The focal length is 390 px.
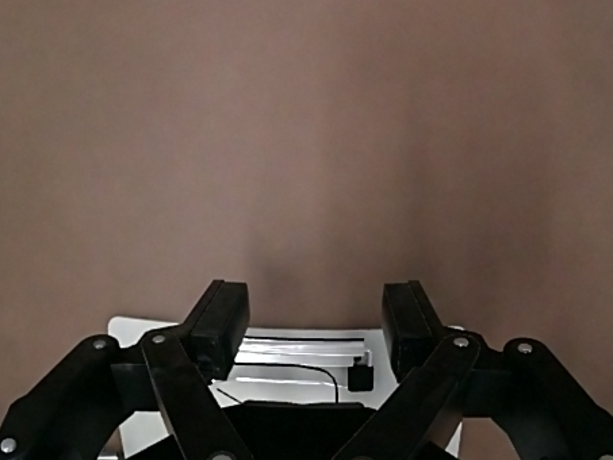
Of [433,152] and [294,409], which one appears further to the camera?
[433,152]

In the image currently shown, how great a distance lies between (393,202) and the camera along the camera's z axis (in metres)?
0.215

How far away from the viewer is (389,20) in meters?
0.216

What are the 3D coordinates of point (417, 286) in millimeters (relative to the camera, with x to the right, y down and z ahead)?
(46, 24, 156)

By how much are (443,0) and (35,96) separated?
30.0cm

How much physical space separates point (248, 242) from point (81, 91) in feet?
0.526

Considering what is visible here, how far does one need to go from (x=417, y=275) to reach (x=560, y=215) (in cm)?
10.3

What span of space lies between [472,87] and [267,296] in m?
0.177

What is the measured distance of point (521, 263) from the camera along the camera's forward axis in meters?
0.210

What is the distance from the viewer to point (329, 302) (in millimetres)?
216

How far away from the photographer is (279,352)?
206 millimetres

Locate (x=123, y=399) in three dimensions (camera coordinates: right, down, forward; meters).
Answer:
(-0.058, 0.054, 0.106)

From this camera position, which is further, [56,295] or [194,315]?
[56,295]

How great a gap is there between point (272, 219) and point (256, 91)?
0.077m

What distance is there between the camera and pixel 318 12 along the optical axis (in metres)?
0.219

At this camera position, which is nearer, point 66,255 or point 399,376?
point 399,376

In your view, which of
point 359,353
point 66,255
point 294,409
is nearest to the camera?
point 294,409

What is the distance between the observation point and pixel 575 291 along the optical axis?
20.7 centimetres

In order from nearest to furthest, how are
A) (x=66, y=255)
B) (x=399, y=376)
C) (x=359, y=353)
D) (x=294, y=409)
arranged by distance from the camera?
1. (x=294, y=409)
2. (x=399, y=376)
3. (x=359, y=353)
4. (x=66, y=255)

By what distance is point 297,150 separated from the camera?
0.716ft

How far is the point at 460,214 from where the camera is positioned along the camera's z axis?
0.696 feet

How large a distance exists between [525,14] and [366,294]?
0.220 m

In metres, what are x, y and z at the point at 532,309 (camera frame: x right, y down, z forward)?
(0.138, 0.051, 0.209)
